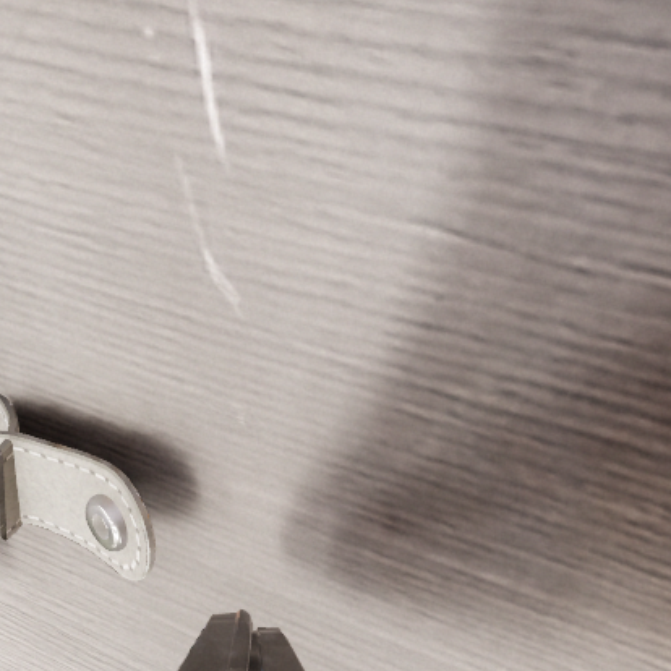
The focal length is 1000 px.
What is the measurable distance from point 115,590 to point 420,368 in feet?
0.314

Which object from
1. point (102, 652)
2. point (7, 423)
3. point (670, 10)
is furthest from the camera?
point (102, 652)

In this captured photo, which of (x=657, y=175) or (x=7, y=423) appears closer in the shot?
(x=657, y=175)

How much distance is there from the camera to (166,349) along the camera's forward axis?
0.461 feet

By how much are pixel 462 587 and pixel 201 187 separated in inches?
2.66

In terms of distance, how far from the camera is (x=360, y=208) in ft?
0.369

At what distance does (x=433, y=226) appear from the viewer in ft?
0.361

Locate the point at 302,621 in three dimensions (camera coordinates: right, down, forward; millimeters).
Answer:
(-6, 48, 166)

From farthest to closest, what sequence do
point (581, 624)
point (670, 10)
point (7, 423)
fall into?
point (7, 423), point (581, 624), point (670, 10)

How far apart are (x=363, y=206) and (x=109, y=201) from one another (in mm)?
36

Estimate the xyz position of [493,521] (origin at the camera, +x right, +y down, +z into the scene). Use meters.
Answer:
(0.021, 0.024, 0.132)

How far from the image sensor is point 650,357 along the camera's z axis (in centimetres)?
10.8

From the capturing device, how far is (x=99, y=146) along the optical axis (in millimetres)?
124

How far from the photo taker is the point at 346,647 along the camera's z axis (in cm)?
16.5

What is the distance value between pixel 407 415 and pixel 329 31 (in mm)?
49

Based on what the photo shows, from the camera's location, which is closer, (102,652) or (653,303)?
(653,303)

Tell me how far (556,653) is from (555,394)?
4.7 cm

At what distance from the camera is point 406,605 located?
0.151m

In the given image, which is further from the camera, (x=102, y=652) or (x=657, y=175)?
(x=102, y=652)

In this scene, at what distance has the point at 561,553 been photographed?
5.13 inches

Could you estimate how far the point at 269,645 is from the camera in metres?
0.130

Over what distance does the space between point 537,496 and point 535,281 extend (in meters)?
0.032

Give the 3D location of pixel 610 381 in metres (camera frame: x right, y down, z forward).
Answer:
(0.030, 0.005, 0.112)
